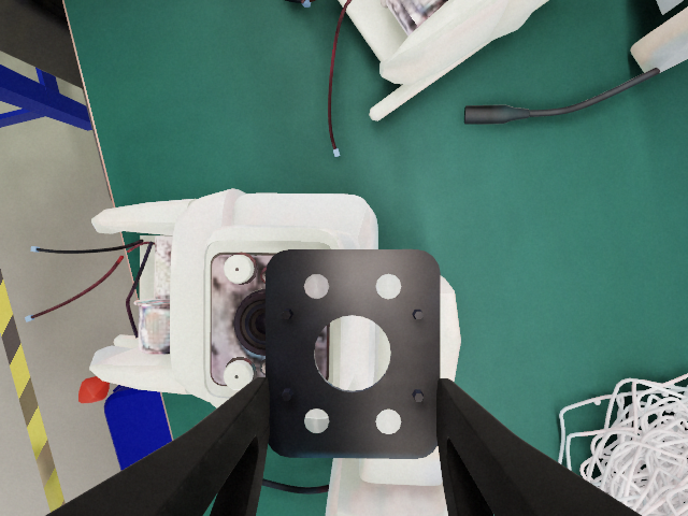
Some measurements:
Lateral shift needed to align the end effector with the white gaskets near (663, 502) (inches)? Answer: 6.5 right
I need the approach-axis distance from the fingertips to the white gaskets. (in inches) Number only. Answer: 2.8
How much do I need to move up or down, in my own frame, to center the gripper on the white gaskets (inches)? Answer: 5.1 down
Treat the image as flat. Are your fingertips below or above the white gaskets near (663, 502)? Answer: above
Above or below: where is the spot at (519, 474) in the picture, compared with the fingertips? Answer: below
